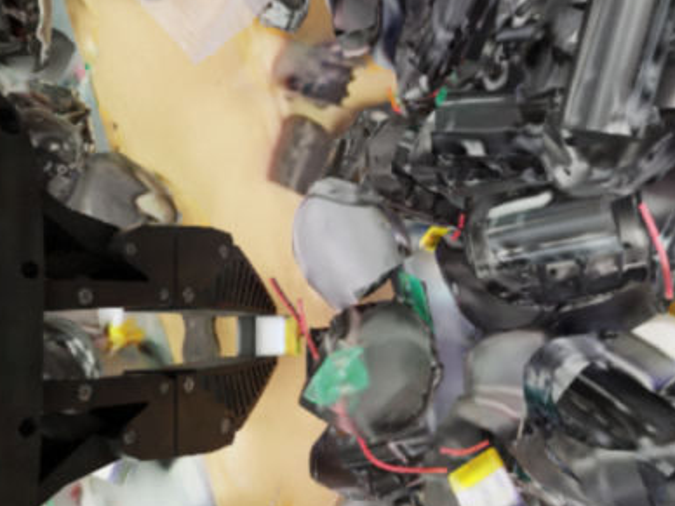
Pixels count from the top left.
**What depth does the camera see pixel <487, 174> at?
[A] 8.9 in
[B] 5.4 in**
B

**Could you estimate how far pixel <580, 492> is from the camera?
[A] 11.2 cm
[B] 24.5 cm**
A

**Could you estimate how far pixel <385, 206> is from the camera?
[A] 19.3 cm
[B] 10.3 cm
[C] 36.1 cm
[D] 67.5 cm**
A

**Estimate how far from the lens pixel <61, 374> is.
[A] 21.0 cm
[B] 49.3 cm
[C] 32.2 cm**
A

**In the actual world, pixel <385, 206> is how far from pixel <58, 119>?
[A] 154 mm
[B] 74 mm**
A

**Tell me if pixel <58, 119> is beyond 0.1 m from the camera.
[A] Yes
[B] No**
A

